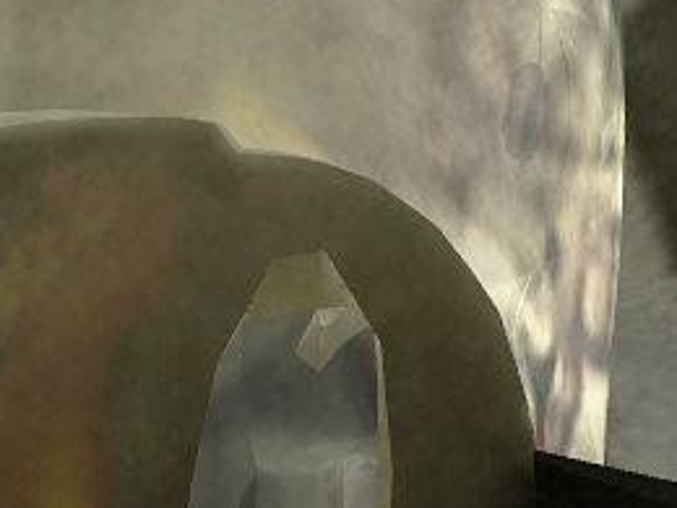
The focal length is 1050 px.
farther item, the point at (233, 264) vs the point at (634, 196) = the point at (634, 196)
camera proximity the point at (259, 217) vs the point at (675, 506) = the point at (675, 506)
distance from camera to the point at (412, 431) = 89 millimetres
